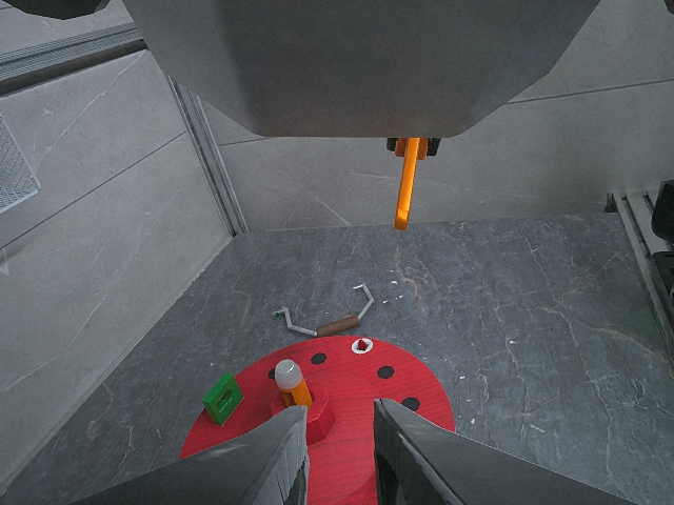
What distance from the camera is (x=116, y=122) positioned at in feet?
2.500

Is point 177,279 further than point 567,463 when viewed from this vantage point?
Yes

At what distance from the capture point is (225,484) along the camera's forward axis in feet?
0.178

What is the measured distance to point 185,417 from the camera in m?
0.571

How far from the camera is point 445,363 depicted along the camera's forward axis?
1.791 feet

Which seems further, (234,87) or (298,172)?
(298,172)

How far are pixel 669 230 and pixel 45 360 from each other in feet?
2.504

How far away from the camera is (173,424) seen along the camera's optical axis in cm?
56.6

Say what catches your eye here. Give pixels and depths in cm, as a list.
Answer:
- white wire basket [24, 198]: 49.2 cm
- bucket handle [337, 329]: 62.9 cm

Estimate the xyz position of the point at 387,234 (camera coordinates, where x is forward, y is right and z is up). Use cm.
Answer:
(84.3, 9.1, 3.3)

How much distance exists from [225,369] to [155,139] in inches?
18.01

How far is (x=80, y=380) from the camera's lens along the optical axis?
0.677m

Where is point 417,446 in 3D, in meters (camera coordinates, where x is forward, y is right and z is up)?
(0.070, 0.012, -0.029)

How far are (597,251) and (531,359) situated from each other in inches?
9.32

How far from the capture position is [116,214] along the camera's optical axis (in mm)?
755

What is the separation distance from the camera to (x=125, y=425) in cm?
58.4

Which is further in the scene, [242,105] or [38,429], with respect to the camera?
[38,429]

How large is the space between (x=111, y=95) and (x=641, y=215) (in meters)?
0.855
